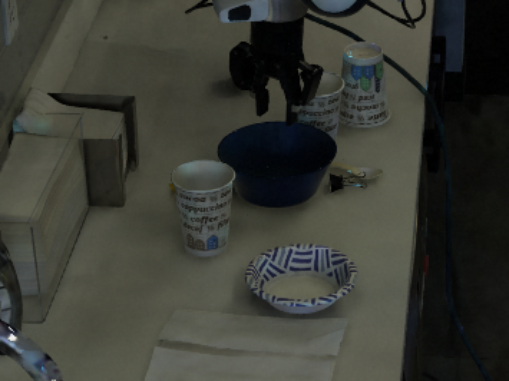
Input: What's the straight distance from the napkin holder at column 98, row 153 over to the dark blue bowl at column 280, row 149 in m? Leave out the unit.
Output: 0.29
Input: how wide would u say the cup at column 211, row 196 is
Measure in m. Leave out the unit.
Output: 0.07
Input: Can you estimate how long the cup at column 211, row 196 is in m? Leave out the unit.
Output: 0.13
